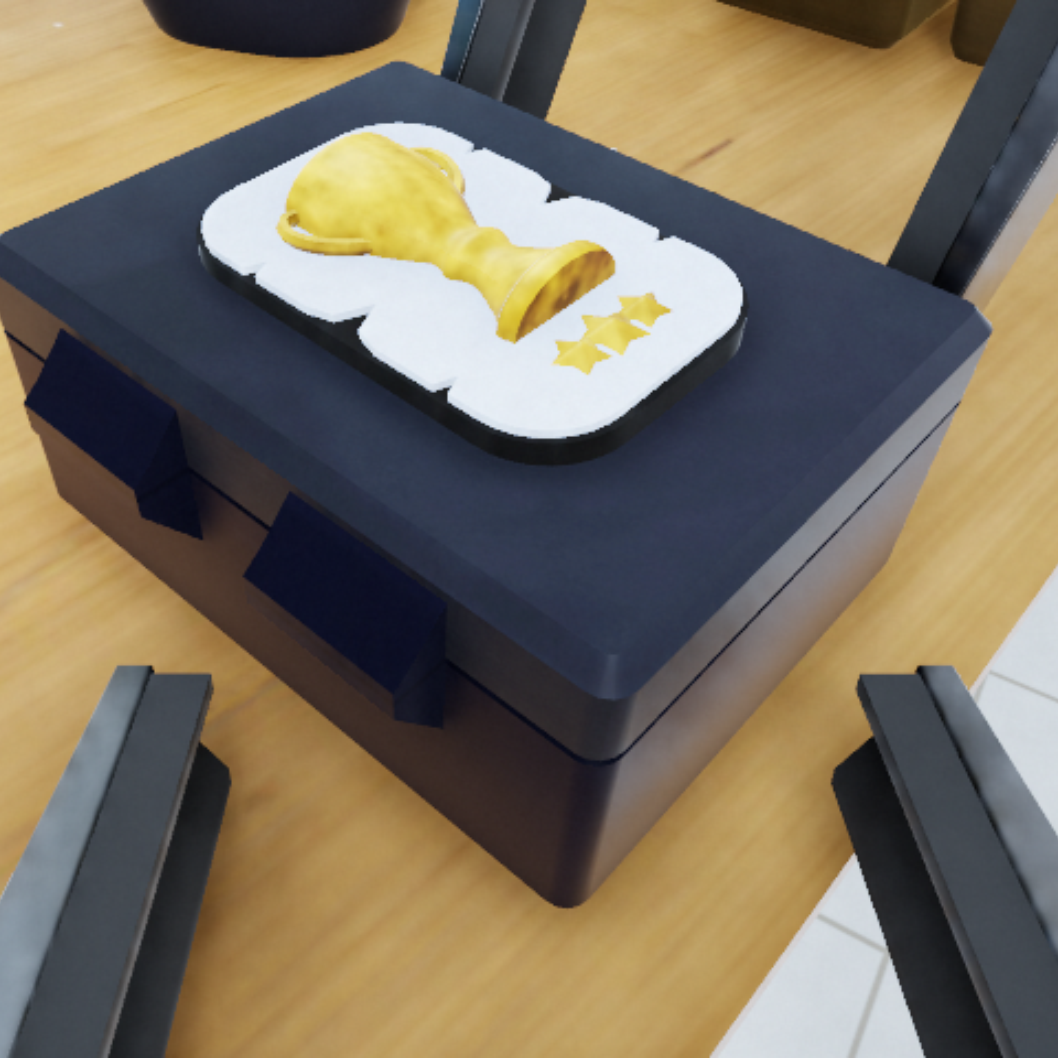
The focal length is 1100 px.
What does the black trophy box at (391, 342) measure across? [meters]
=> 0.123
